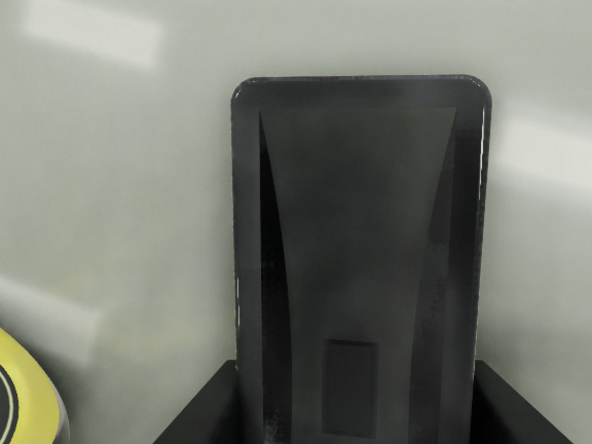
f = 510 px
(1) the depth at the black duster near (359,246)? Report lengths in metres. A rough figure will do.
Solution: 0.10
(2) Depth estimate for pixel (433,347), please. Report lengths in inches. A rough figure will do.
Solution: 4
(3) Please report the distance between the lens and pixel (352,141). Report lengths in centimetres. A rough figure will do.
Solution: 9
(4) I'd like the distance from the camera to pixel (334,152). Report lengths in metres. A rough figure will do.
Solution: 0.09
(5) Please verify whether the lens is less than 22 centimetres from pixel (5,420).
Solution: Yes
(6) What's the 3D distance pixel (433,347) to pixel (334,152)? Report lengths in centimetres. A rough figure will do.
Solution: 4
